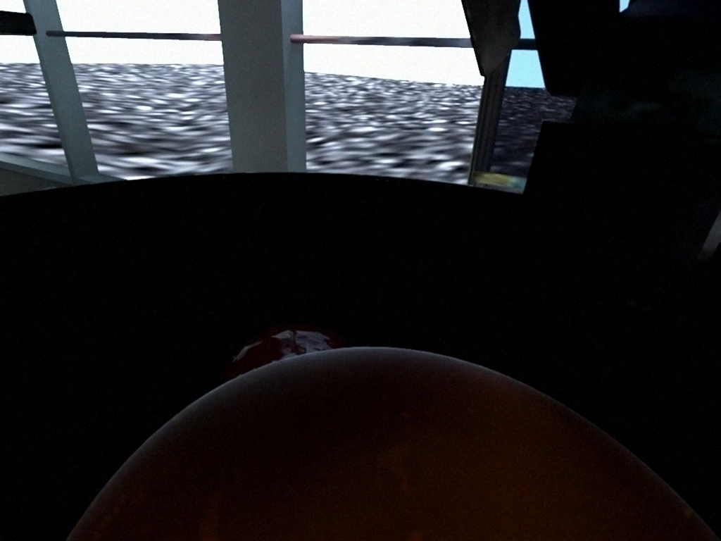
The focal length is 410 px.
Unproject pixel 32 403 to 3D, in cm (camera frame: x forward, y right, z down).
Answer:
(8.9, -7.1, 2.9)

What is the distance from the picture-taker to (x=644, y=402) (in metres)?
0.086

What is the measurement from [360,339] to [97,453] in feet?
0.228

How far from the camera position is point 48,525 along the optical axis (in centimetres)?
8.2

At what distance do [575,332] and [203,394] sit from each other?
3.65 inches

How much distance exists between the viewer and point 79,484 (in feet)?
0.292

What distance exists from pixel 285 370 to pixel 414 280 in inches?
2.78

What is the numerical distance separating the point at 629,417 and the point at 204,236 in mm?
109

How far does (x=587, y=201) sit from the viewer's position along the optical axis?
0.052 metres

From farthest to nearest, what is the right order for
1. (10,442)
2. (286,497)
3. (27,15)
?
(27,15)
(10,442)
(286,497)

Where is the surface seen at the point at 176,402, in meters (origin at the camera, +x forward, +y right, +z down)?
(0.106, -0.048, 0.034)

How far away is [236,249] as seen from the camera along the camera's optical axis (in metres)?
0.113

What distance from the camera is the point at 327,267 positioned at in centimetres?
12.0

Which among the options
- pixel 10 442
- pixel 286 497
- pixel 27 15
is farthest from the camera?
pixel 27 15

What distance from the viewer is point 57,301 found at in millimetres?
92

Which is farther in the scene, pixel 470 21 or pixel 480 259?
pixel 480 259

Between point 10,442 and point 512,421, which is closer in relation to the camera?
point 512,421

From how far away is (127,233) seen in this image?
100mm

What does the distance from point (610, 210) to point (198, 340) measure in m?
0.101

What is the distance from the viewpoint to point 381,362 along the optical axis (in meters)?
0.054

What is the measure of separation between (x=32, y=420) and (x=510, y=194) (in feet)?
0.395

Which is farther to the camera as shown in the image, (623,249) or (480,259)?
(480,259)

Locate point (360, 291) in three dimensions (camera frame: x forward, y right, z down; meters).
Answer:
(0.121, 0.000, 0.006)
